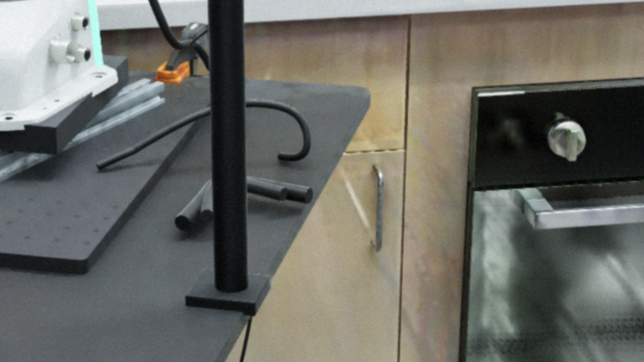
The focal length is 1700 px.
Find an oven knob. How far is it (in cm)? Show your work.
Pixel: (560, 137)
Edges: (551, 128), (582, 149)
Size in pixels = √((582 - 551)² + (149 - 128)²) = 37 px
Real size ≈ 4.6 cm
Distance = focal length · real size / size in pixels = 1700 · 4.6 / 37 = 211.4 cm
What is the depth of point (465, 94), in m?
2.09
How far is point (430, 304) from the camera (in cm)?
220.4
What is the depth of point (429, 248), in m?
2.17
